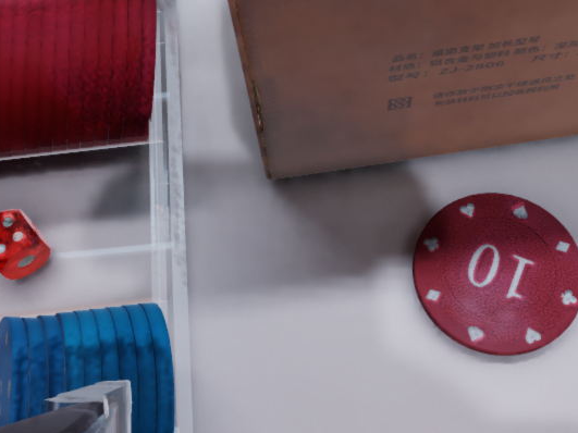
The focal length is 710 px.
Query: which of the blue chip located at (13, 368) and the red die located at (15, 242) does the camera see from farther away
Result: The red die
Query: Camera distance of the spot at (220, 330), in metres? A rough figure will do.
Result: Approximately 0.16 metres
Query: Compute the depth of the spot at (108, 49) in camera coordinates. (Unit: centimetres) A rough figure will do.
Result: Approximately 15 centimetres
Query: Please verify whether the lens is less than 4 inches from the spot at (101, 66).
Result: No
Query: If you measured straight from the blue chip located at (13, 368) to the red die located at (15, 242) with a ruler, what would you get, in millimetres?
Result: Approximately 42 millimetres
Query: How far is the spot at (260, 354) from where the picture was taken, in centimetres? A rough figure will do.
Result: Approximately 16 centimetres
